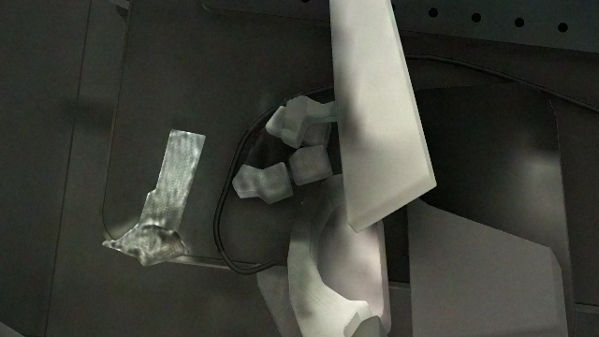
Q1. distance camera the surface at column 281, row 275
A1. Around 99.2 cm

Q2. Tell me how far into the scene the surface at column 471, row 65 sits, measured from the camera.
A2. Around 100.3 cm

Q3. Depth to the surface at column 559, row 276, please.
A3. Around 92.9 cm

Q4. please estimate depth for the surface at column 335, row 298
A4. Around 95.6 cm

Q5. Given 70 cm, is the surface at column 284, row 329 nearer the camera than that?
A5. No

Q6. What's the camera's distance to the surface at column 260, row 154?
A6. Around 100.4 cm

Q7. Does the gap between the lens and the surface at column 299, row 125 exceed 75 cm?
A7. Yes

